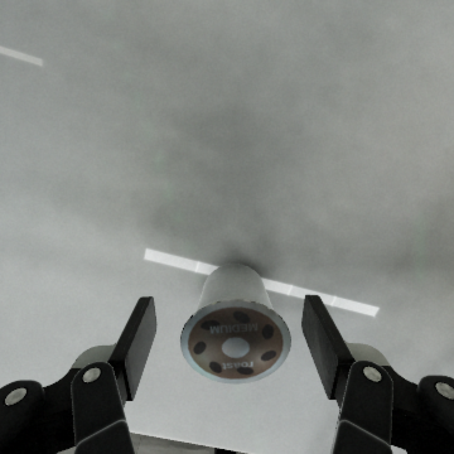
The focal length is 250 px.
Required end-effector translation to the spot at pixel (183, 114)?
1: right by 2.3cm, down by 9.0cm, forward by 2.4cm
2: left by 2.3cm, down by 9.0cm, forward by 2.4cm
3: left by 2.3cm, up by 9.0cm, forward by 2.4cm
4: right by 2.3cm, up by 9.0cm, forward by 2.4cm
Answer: 3
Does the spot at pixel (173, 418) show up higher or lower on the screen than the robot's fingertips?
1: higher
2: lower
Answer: 2
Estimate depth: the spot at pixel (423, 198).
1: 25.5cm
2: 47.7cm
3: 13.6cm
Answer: 3
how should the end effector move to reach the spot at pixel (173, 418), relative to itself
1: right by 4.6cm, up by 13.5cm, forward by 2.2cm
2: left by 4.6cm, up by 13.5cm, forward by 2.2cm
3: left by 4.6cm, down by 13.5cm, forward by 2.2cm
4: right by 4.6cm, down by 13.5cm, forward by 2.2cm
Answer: 3
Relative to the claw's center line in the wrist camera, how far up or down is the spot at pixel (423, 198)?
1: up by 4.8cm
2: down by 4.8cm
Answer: 1
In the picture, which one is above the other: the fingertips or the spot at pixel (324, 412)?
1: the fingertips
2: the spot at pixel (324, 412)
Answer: 1
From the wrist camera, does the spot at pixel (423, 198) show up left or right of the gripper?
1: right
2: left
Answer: 1
